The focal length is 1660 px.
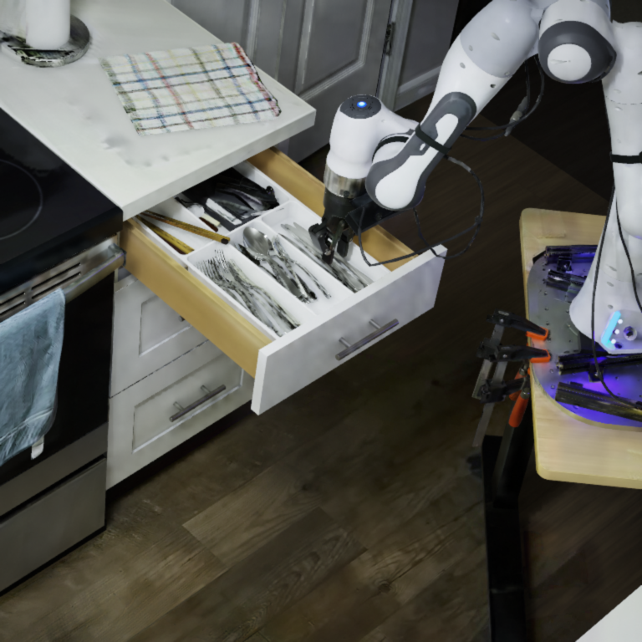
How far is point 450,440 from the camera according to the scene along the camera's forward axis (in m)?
3.860

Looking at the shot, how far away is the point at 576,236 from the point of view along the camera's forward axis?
328.2 centimetres

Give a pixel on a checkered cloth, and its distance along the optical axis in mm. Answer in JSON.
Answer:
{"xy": [171, 89], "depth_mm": 3176}

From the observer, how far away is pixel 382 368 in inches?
157.59

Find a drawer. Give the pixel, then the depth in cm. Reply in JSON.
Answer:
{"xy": [325, 344], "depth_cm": 292.3}

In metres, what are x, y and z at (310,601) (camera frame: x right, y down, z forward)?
(-0.022, 0.588, 3.488)

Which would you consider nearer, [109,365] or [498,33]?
[498,33]

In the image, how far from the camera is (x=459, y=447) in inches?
151.50

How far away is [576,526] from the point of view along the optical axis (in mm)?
3720

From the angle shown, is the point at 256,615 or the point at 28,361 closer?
the point at 28,361

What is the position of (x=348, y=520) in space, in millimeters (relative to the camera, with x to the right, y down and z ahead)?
(60, 438, 3655)

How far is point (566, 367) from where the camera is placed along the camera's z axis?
9.756 ft

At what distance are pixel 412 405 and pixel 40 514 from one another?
1.004 meters

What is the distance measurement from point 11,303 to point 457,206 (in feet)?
6.166

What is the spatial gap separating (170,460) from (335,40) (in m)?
1.237

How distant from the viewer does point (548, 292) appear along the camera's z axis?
123.57 inches

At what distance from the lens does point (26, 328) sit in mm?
2806

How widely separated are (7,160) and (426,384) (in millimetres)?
1365

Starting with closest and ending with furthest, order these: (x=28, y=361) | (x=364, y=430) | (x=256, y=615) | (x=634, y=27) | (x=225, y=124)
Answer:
(x=634, y=27)
(x=28, y=361)
(x=225, y=124)
(x=256, y=615)
(x=364, y=430)
